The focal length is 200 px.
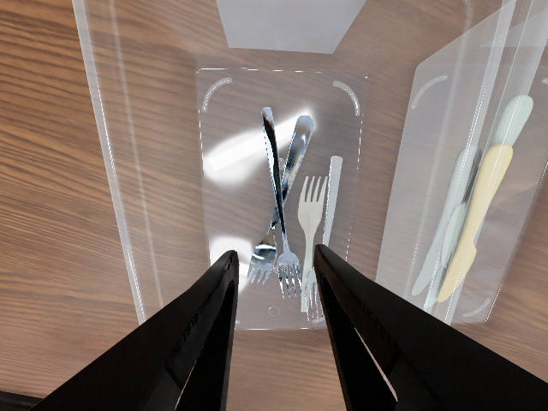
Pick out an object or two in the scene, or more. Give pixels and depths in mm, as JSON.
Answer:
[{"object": "white fork", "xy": [307, 213], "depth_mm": 207}, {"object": "silver fork", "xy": [275, 158], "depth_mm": 184}]

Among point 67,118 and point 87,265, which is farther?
point 87,265

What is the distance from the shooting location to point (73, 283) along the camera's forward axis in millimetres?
227

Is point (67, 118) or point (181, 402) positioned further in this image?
point (67, 118)

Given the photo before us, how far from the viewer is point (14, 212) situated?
0.20 metres

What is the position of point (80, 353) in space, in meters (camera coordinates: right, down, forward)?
(-0.251, 0.192, 0.255)

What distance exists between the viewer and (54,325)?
0.24 metres

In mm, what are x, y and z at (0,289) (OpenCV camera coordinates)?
(-317, 98, 227)

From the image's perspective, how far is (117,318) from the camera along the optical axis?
0.24 m

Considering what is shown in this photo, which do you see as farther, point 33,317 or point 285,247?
point 33,317

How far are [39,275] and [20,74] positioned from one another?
0.21 m

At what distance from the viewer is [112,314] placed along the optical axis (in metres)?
0.24

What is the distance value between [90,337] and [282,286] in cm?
25.5

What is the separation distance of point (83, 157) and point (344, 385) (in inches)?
10.46

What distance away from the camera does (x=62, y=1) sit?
0.519 ft

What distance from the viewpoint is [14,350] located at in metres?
0.25

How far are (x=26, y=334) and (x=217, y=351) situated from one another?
352 mm

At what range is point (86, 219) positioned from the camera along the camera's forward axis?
0.21 m
